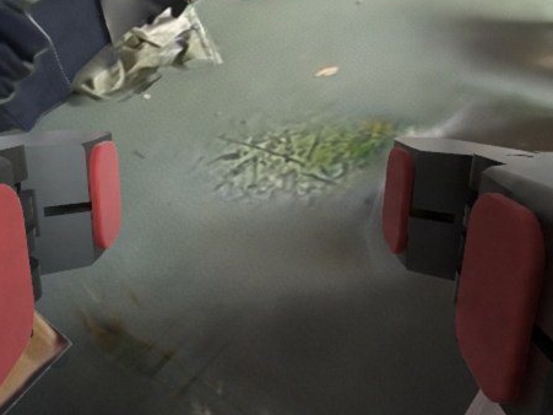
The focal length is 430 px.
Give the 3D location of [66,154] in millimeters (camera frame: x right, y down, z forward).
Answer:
(-60, -15, 123)

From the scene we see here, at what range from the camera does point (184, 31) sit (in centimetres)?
95.9

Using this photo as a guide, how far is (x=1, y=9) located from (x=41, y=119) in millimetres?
249

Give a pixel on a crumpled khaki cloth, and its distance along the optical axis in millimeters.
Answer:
[168, 28], 948 millimeters

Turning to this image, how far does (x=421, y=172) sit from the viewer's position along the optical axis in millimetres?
130

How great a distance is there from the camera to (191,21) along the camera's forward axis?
97.9cm

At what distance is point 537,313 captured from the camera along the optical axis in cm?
6.6

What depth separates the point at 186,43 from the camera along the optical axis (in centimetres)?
93.8

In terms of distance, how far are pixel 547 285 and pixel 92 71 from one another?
943 mm

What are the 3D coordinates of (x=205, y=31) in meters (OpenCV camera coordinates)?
(-0.161, -0.398, 0.978)

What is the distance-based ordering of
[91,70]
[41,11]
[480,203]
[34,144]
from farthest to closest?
[91,70]
[41,11]
[34,144]
[480,203]

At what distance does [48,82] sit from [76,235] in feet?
2.558

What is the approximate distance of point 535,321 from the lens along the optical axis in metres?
0.067

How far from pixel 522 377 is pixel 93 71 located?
943 millimetres

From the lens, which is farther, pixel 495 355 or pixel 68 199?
pixel 68 199

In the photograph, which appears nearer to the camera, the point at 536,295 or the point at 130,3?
the point at 536,295

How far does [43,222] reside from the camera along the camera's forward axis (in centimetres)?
12.3

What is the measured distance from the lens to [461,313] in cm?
9.1
